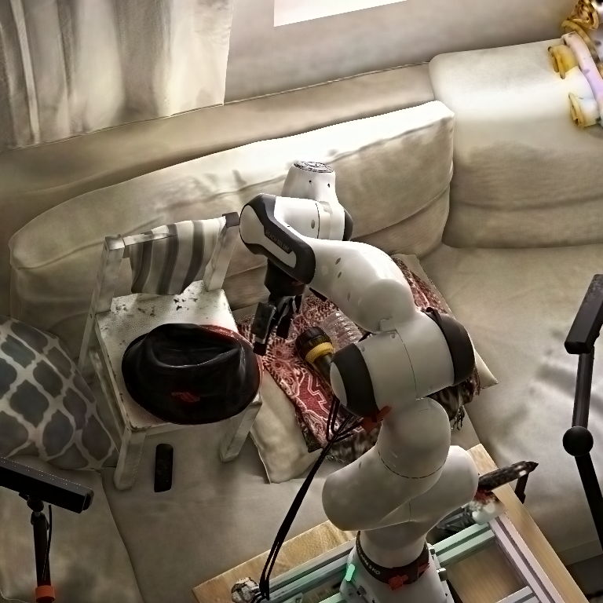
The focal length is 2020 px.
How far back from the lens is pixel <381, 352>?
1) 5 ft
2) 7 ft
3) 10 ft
3

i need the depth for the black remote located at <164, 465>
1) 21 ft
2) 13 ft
2

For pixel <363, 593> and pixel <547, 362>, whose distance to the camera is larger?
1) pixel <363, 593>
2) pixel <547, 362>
2

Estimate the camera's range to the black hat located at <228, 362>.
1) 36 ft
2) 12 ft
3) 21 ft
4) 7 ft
2

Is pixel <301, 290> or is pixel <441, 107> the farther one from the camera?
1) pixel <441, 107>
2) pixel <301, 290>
1

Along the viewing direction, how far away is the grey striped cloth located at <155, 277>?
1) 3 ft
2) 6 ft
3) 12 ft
3

